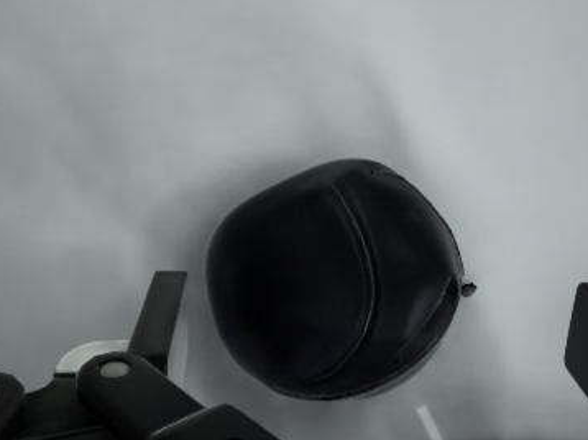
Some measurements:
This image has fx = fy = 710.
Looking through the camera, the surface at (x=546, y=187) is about 18.9 centimetres away.
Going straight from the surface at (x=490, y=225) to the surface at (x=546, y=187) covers 1.7 centimetres.
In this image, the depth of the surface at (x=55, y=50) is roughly 16.7 centimetres.
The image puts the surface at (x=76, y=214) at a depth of 18.2 centimetres.
